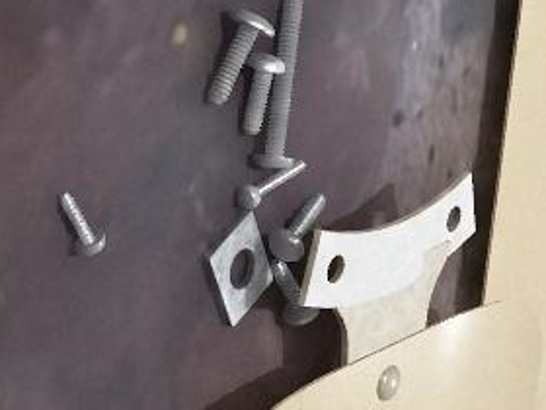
How far off is the long bolt seen at (295, 0) from whoever took this picture (cm)? 37.4 cm.
How far off is the stubby bolt seen at (262, 86) from whoever took this picture (cm)? 36.8 cm.
How far off is the short bolt seen at (248, 34) from whoever took this picture (cm)? 35.7 cm.
How far off is the square metal washer seen at (240, 233) from whoever took this picture (cm)? 37.7 cm.
How far off is the point at (517, 309) from whoever took this picture (cm)? 44.3 cm.
